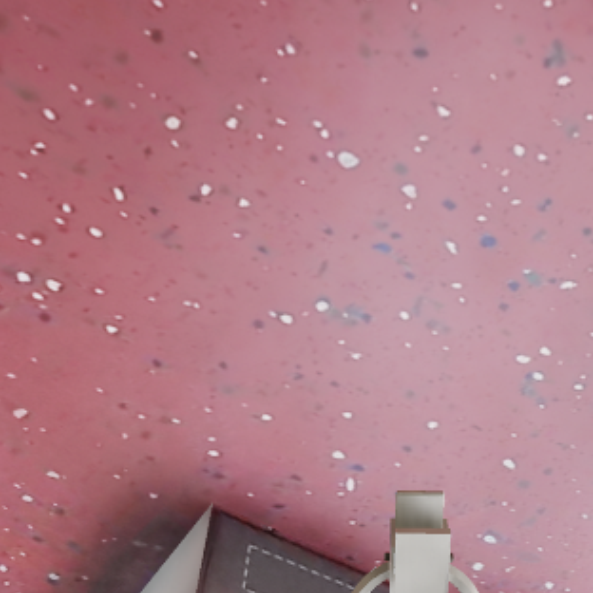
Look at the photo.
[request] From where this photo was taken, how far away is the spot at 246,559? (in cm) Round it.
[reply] around 25 cm
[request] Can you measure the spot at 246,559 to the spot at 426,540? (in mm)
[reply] around 150 mm
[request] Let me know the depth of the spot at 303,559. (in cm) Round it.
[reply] around 26 cm
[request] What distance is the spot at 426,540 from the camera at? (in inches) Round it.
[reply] around 4 in
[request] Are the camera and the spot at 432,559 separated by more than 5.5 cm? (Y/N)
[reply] Y
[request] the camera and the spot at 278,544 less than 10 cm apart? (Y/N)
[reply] N
